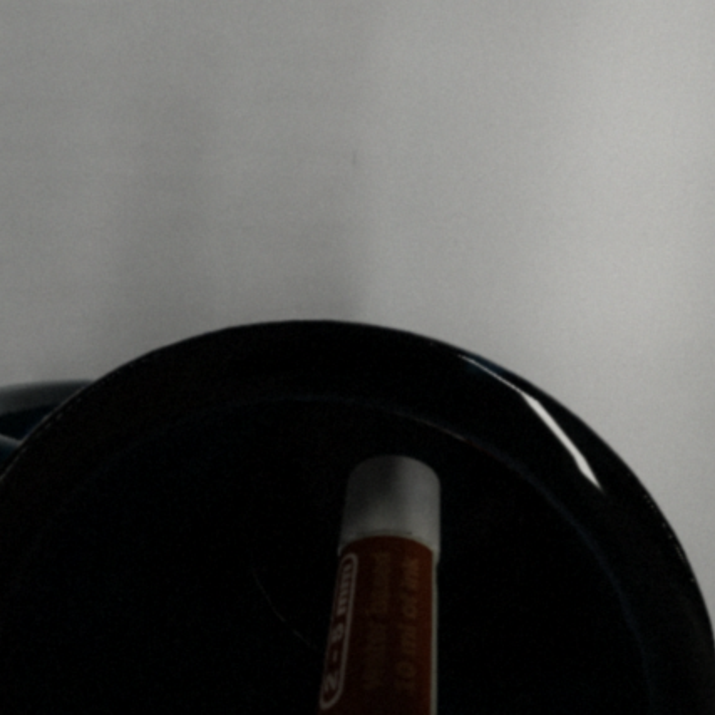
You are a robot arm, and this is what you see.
[request] Depth to the point at (10, 161), please. Measure in centimetres.
[reply] Approx. 17.7 cm
[request] Depth to the point at (221, 288), please. Measure in centimetres.
[reply] Approx. 16.8 cm
[request] Depth to the point at (236, 524), please. Measure in centimetres.
[reply] Approx. 15.3 cm
[request] Depth to the point at (46, 221), please. Measure in centimetres.
[reply] Approx. 17.6 cm
[request] Depth to the point at (146, 302), please. Measure in centimetres.
[reply] Approx. 17.2 cm
[request] Depth to the point at (139, 417), please. Measure in centimetres.
[reply] Approx. 7.3 cm
[request] Estimate the camera's range to the point at (67, 444). Measure in centimetres.
[reply] Approx. 7.5 cm
[request] How long would a straight line from the point at (236, 524) to the point at (67, 444) be, in centimetres?
[reply] Approx. 8.5 cm
